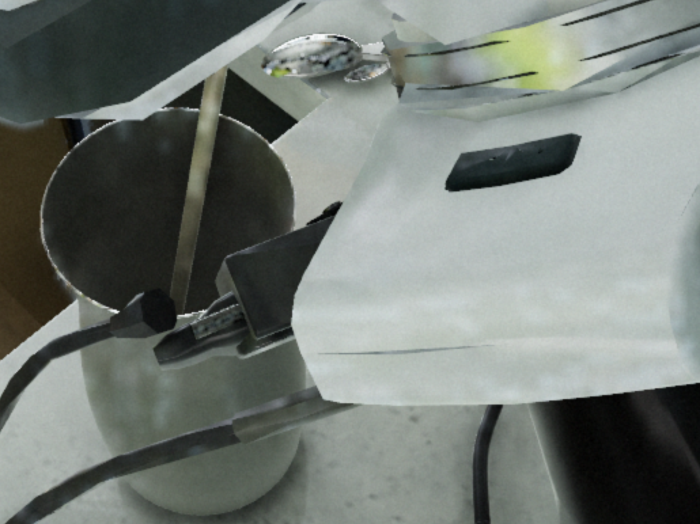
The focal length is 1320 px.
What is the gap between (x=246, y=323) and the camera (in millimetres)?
319

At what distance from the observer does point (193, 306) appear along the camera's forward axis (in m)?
0.543

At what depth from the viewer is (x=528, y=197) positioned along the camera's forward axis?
199mm

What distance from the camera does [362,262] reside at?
0.206 metres

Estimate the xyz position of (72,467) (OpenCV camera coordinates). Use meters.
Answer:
(-0.115, 0.086, 0.537)

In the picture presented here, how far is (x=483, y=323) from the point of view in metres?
0.187

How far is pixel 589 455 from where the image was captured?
25.3cm

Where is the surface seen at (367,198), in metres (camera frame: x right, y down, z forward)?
(0.003, -0.010, 0.223)

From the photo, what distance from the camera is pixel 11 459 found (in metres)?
0.538

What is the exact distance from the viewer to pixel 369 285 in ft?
0.658
